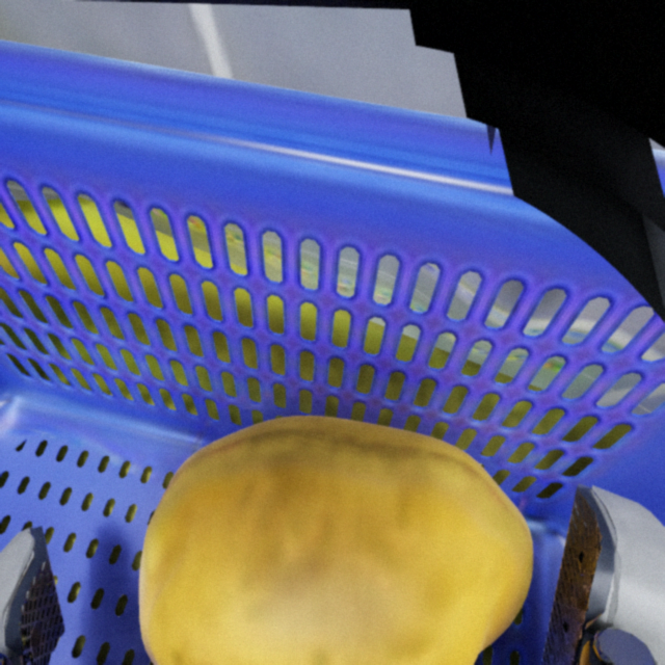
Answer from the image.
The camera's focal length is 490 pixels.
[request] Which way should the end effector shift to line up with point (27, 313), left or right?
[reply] I'd say left.
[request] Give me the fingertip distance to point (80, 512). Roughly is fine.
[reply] 7 centimeters away.
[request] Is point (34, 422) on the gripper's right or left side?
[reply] Left, that's it.
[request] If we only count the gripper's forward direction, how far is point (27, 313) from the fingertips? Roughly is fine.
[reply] It's 1 centimeter.
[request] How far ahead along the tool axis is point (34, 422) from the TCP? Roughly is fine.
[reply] Looks like 3 centimeters.
